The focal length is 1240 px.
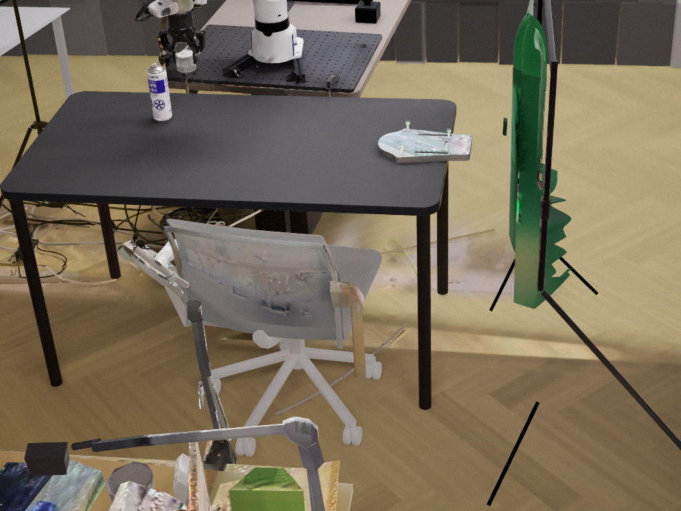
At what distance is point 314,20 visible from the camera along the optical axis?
4564 millimetres

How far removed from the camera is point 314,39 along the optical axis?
14.381ft

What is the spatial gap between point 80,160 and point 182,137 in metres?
0.32

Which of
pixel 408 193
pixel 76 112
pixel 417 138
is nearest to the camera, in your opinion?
pixel 408 193

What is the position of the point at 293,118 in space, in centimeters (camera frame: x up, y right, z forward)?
(43.1, -14.8, 389.8)

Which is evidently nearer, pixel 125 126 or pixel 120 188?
pixel 120 188

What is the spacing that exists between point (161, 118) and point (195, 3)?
0.41 meters

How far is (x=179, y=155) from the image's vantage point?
12.223 feet

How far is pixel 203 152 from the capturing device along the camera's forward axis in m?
3.74

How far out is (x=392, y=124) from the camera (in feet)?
12.56

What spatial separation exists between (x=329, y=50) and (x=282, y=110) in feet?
1.47

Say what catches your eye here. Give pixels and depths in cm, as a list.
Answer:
- board (449,147): 364.1 cm
- spray can (157,86): 385.9 cm

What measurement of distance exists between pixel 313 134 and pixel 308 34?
0.75 m

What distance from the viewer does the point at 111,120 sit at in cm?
395.4

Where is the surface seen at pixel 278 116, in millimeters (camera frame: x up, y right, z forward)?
(442, -195, 3919)

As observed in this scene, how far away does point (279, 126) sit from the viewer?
385.9 centimetres

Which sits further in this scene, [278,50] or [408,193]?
[278,50]

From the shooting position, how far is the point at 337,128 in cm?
382.8
